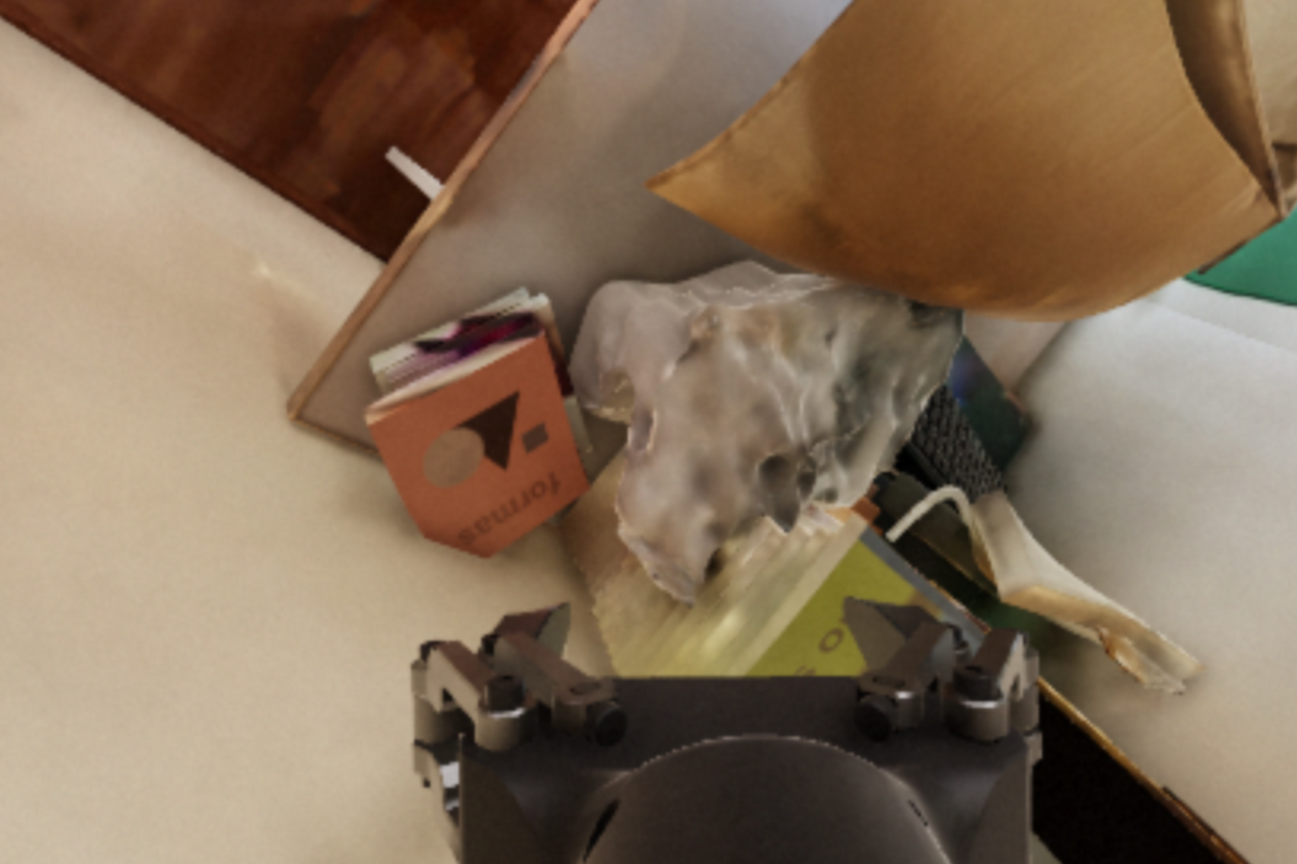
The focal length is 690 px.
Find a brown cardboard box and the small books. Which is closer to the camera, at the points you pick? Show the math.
Brown cardboard box: at (967, 125), depth ≈ 26.1 cm
Small books: at (498, 473), depth ≈ 34.3 cm
Compare the depths: 26.1 < 34.3
Closer to the camera: brown cardboard box
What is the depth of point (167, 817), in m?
0.148
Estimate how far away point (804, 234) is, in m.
0.296
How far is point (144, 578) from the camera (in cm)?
19.9
